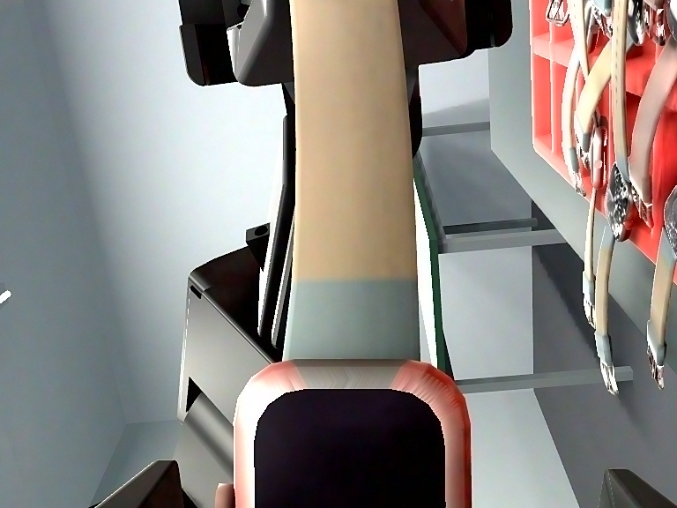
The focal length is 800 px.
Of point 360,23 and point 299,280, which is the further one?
point 360,23

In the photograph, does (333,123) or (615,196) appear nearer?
(333,123)

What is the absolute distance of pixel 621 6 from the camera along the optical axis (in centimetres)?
40.4

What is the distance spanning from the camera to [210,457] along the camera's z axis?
50.1 centimetres

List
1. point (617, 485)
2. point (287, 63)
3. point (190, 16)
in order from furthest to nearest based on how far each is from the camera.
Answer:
point (190, 16)
point (287, 63)
point (617, 485)

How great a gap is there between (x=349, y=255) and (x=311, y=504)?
0.131ft

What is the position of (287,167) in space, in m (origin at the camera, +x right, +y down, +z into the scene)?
(-0.023, -0.040, 0.368)

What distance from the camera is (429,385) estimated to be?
0.115 meters

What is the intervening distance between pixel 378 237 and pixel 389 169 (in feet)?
0.044

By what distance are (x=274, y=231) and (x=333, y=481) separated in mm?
269

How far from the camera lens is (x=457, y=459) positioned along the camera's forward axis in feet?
0.375

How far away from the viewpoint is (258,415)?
4.58 inches

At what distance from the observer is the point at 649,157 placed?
390mm

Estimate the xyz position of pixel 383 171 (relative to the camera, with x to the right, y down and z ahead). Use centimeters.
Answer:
(0.8, -1.4, 13.8)

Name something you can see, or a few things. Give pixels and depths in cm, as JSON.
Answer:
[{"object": "cream watch", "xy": [654, 325], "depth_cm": 43.0}]

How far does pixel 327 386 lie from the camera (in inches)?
4.55

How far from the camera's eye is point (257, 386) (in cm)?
11.8

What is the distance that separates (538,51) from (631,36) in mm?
238
